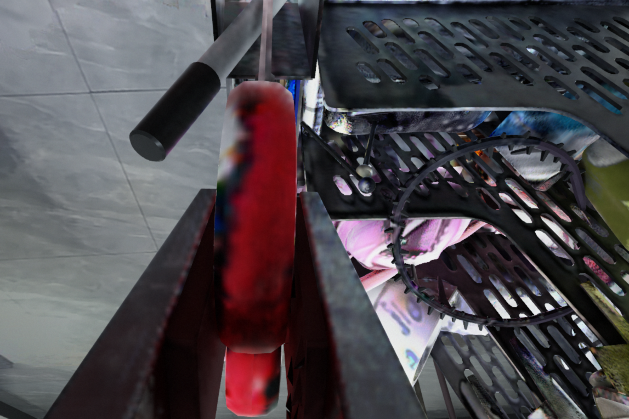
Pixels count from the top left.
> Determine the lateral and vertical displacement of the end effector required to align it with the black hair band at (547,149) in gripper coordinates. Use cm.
The gripper should go 15.3 cm right and 1.5 cm down.
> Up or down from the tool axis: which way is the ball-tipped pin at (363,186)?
In the tool frame, pointing straight at the ball-tipped pin at (363,186) requires the gripper to move down.
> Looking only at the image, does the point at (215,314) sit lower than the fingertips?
Yes.
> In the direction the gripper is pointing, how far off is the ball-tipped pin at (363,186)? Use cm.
Looks like 14.0 cm.
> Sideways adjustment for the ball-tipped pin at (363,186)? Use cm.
Best guess: 5.2 cm right.
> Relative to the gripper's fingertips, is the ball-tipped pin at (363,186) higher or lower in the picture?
The ball-tipped pin at (363,186) is higher in the picture.
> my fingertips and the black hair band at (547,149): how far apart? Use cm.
My estimate: 21.1 cm.
